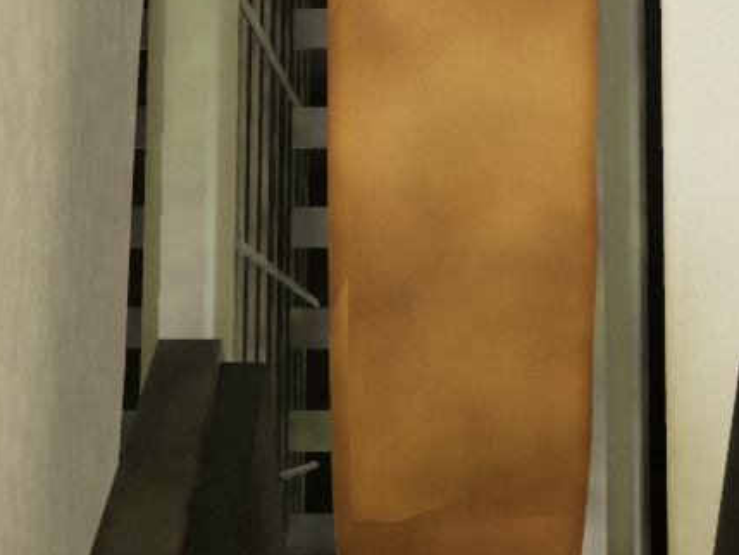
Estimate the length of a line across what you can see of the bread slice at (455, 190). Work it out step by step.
Real size ≈ 1.6 cm
Edges: (327, 190), (597, 190)
Apparent size = 597 − 327 = 270 px
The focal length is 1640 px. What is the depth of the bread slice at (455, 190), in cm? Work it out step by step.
Depth = focal length × real size / apparent size = 1640 × 1.6 / 270 = 9.7 cm
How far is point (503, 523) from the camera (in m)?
0.101
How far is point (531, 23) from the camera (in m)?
0.095
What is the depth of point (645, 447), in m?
0.144
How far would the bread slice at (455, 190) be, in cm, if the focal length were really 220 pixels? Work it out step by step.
Depth = focal length × real size / apparent size = 220 × 1.6 / 270 = 1.3 cm
